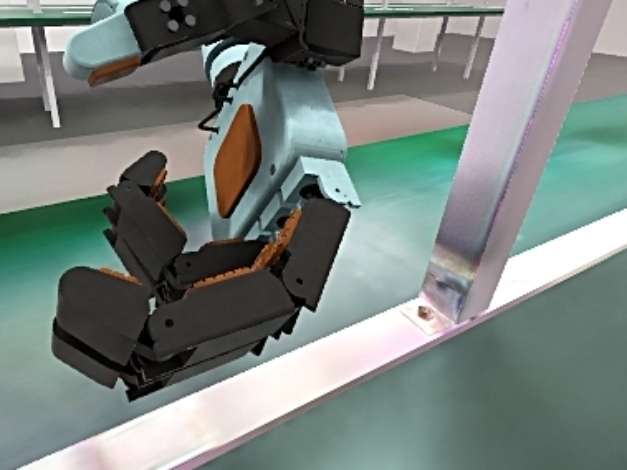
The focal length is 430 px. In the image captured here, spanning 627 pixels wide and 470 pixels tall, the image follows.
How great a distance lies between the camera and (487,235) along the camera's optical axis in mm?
343

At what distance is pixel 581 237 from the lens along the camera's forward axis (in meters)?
0.548

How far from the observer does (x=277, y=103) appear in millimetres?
189

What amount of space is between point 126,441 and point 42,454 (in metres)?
0.048

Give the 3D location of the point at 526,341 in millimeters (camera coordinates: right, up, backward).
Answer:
(162, -82, -398)

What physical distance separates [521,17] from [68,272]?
29.7 centimetres

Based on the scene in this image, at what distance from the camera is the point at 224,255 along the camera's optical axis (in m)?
0.196

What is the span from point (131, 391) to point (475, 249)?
0.279 m

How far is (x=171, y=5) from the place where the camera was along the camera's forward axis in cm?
13.8

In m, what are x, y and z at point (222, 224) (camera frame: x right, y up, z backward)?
(-0.056, 0.008, -0.243)

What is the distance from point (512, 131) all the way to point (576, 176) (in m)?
0.475

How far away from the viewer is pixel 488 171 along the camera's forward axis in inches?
12.88

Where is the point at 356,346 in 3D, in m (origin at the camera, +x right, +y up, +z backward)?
(0.025, -0.082, -0.347)

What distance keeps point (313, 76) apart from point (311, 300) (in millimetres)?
119

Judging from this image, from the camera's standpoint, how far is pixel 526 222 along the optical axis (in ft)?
1.851

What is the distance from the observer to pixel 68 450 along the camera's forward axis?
23.7cm

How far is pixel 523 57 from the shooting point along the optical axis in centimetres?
28.8

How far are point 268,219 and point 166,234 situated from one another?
49 mm
